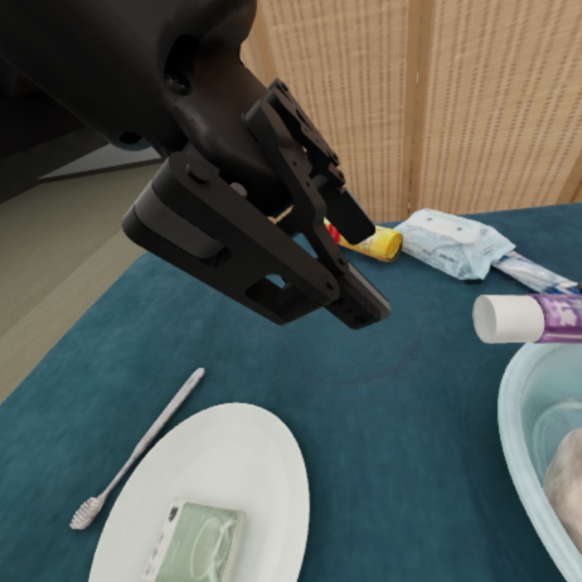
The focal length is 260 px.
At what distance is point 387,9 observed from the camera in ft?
2.15

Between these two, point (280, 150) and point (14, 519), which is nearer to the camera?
point (280, 150)

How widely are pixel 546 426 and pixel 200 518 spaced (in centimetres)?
35.2

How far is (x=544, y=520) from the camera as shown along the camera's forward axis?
151 millimetres

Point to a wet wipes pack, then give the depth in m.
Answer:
(467, 252), 0.372 m

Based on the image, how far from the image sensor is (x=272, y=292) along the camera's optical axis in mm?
93

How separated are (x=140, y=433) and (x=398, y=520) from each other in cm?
32.3

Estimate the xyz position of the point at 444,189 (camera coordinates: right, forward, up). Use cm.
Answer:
(61.5, 90.2, 40.1)

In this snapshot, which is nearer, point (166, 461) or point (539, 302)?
point (539, 302)

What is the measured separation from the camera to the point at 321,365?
0.36 m

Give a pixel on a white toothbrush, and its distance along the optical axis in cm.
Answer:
(81, 517), 31.9 cm

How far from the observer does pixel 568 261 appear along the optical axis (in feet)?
1.16

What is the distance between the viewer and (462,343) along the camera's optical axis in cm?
32.3

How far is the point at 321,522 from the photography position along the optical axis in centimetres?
25.7

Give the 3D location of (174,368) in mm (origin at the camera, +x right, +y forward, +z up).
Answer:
(-168, 438, -116)

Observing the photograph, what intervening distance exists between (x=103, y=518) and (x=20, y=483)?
14.2 centimetres

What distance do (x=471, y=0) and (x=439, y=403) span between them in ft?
3.16

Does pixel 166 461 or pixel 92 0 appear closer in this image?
pixel 92 0

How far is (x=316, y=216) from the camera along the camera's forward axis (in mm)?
92
